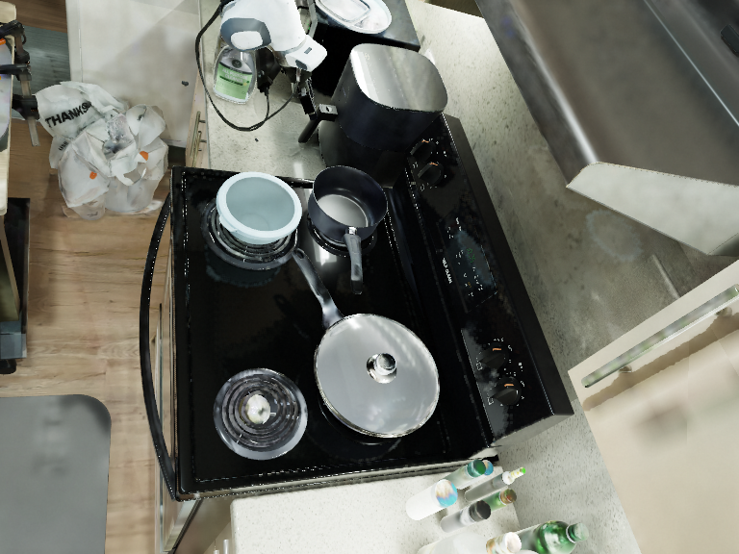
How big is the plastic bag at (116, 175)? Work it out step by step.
Real size ≈ 39.0 cm
Edge pixels: (104, 115), (124, 212)
Size in pixels = √((124 − 104)² + (212 − 115)²) = 99 px
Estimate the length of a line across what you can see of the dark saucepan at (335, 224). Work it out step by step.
Real size ≈ 15.4 cm
Edge pixels: (309, 217), (370, 235)
Size in pixels = √((370 − 309)² + (235 − 217)²) = 64 px
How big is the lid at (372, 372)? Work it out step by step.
Real size ≈ 27.1 cm
Edge pixels: (328, 328), (424, 423)
Size in pixels = √((424 − 328)² + (423 − 328)²) = 135 px
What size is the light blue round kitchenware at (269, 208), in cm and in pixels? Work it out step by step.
Real size ≈ 18.4 cm
Edge pixels: (218, 193), (300, 218)
Size in pixels = √((300 − 218)² + (218 − 193)²) = 86 px
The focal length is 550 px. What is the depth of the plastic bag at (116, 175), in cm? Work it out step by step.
Depth = focal length × real size ÷ size in pixels = 550 × 39.0 ÷ 99 = 216.7 cm
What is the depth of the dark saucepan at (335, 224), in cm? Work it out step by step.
Depth = focal length × real size ÷ size in pixels = 550 × 15.4 ÷ 64 = 132.3 cm
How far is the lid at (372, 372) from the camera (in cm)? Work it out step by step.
Depth = focal length × real size ÷ size in pixels = 550 × 27.1 ÷ 135 = 110.4 cm
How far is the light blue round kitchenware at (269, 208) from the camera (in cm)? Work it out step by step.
Depth = focal length × real size ÷ size in pixels = 550 × 18.4 ÷ 86 = 117.7 cm
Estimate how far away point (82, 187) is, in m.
2.047
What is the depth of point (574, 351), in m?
1.071
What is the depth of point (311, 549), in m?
1.023
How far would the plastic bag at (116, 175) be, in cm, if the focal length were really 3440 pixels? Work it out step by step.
Depth = focal length × real size ÷ size in pixels = 3440 × 39.0 ÷ 99 = 1355.2 cm
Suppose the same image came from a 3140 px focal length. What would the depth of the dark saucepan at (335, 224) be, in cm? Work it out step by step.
Depth = focal length × real size ÷ size in pixels = 3140 × 15.4 ÷ 64 = 755.6 cm
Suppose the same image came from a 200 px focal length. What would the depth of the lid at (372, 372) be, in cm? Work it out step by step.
Depth = focal length × real size ÷ size in pixels = 200 × 27.1 ÷ 135 = 40.1 cm
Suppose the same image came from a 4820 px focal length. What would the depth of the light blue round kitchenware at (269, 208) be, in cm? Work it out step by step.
Depth = focal length × real size ÷ size in pixels = 4820 × 18.4 ÷ 86 = 1031.3 cm
